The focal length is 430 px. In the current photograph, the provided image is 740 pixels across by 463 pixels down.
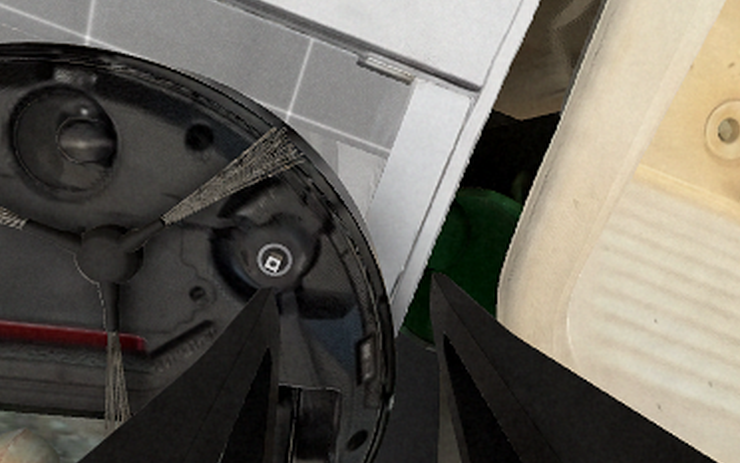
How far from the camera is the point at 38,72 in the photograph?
0.16m

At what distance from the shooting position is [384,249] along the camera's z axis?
25.9cm

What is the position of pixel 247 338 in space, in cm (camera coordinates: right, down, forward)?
(-2.4, 2.0, 8.4)

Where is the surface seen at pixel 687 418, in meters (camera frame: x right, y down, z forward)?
(0.197, 0.115, 0.284)

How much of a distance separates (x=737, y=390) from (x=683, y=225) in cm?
12.7

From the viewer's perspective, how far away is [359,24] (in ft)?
0.73

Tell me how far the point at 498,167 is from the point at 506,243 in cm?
45.3

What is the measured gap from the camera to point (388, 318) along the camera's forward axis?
211mm

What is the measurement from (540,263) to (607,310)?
3.87 inches

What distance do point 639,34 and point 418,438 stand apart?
44.21 inches

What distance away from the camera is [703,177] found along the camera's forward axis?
1.526 ft

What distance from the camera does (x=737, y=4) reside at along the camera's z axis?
1.396 feet

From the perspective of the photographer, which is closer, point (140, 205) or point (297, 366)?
point (140, 205)

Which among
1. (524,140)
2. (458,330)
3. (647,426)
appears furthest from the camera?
(524,140)

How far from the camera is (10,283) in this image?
0.592 feet

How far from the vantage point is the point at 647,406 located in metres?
0.28

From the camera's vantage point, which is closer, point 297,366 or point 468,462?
point 468,462
